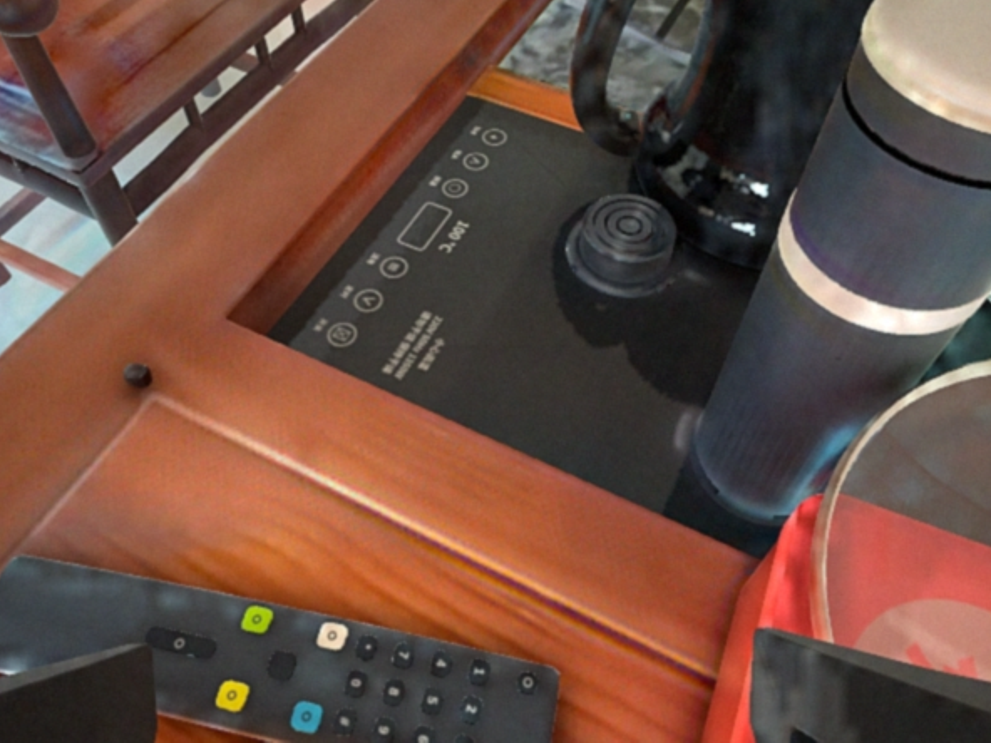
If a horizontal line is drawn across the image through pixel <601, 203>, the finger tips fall below it.
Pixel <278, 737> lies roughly 5.7 in from the fingertips.
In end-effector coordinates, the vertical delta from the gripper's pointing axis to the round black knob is 1.8 in up.
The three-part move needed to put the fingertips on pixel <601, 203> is 2.3 in right, 2.7 in up and 11.4 in forward.
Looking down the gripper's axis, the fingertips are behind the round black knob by 10.4 in.
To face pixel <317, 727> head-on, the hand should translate 1.7 in left and 3.1 in down.
